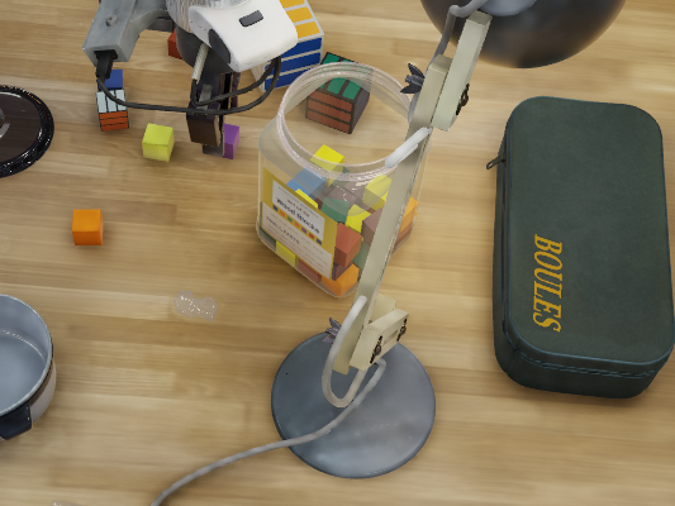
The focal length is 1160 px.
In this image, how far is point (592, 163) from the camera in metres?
1.149

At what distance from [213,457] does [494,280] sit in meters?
0.323

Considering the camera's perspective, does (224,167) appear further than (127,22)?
Yes

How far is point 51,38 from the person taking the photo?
1.285 meters

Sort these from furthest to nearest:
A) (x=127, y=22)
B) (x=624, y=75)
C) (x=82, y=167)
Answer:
(x=624, y=75), (x=82, y=167), (x=127, y=22)

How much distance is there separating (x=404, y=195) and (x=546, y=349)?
32.9 cm

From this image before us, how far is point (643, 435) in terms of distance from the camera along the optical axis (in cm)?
107.3

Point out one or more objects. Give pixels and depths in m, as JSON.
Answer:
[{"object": "orange block", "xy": [84, 230], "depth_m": 1.121}, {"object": "lamp cord", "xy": [350, 410], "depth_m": 1.003}, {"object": "dark green case", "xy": [575, 197], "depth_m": 1.125}, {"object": "yellow block", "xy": [164, 144], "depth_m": 1.184}]

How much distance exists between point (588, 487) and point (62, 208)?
0.574m

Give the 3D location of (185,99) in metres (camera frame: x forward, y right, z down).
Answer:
(1.252, -0.163, -0.165)

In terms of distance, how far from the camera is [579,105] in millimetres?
1190

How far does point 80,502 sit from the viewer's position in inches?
39.41

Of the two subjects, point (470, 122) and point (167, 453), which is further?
point (470, 122)

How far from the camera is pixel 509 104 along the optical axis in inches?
50.41

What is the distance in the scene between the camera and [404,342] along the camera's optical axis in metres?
1.109

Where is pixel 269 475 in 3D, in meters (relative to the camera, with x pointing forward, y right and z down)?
(1.027, -0.060, 0.196)

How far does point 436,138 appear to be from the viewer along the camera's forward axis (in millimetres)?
1247

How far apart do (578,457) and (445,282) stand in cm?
21.3
